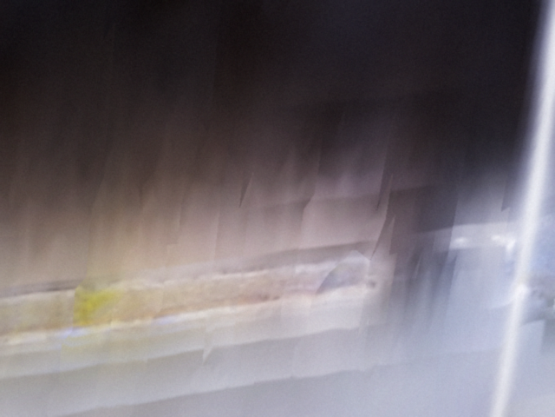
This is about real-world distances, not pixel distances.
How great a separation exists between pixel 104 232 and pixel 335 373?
0.39m

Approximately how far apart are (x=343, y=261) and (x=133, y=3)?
0.45 meters

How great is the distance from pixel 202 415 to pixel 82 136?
436 mm

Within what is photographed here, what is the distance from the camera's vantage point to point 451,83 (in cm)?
187.5

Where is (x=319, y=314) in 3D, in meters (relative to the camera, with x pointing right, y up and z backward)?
(0.051, -0.128, -1.995)

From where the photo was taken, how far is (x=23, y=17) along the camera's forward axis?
1.67 m

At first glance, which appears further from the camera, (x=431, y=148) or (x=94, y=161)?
(x=431, y=148)

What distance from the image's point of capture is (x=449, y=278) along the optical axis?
2.03 meters

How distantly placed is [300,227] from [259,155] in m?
0.12

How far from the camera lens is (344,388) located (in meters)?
2.07

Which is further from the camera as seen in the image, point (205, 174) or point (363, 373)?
point (363, 373)

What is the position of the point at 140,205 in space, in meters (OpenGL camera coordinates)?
(-0.153, 0.003, -1.836)

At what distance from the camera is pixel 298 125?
6.044ft

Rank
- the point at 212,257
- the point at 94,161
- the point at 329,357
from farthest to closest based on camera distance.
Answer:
the point at 329,357 > the point at 212,257 > the point at 94,161

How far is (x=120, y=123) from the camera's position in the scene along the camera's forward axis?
176.9 centimetres

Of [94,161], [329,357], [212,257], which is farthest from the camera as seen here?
[329,357]

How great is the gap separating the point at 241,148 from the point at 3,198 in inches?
10.51

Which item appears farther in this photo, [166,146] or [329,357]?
[329,357]

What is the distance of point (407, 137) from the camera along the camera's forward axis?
1.89 meters

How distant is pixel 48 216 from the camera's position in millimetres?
1807

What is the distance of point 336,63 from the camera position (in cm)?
181.6

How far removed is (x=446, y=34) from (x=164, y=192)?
1.180 feet

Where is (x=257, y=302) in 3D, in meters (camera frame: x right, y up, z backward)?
(-0.023, -0.112, -1.956)
